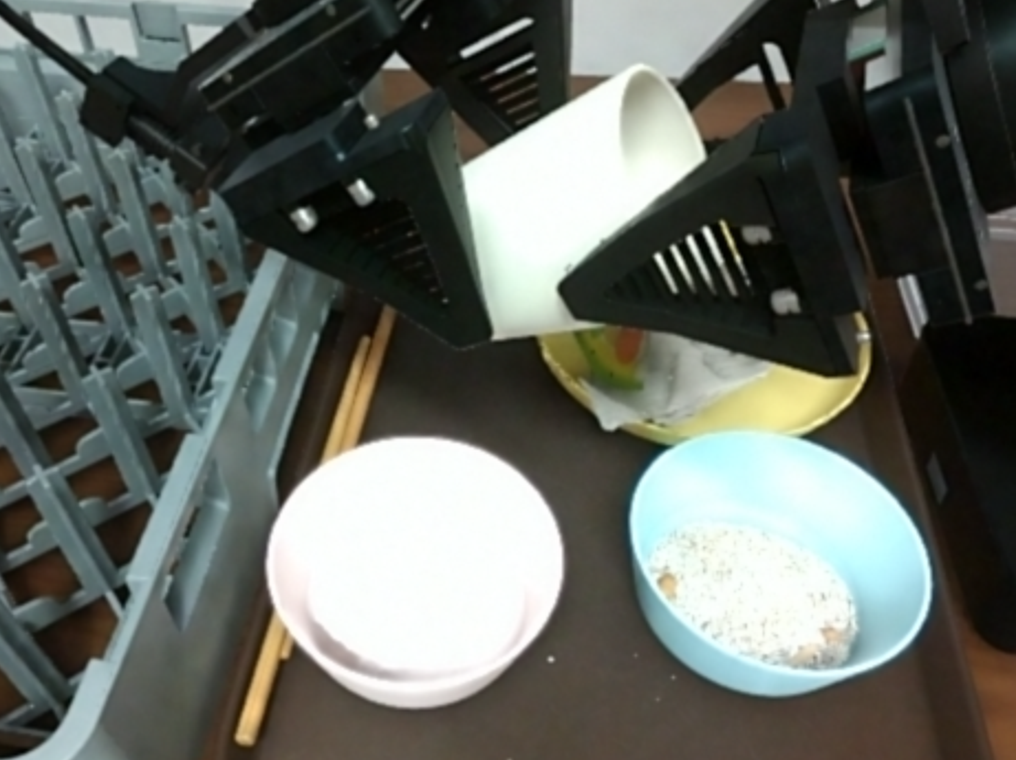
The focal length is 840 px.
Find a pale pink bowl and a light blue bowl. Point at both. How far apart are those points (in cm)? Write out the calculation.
Pale pink bowl: pixel (419, 573), depth ~ 38.8 cm
Light blue bowl: pixel (862, 514), depth ~ 37.3 cm
Gap in the image plane ~ 19.9 cm
Depth gap = 38.8 - 37.3 = 1.5 cm
Total distance = sqrt(gap in the image plane**2 + depth gap**2) = sqrt(19.9**2 + 1.5**2) = 20.0 cm
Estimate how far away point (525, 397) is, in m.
0.46
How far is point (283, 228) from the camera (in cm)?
22.8
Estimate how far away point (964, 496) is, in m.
0.38
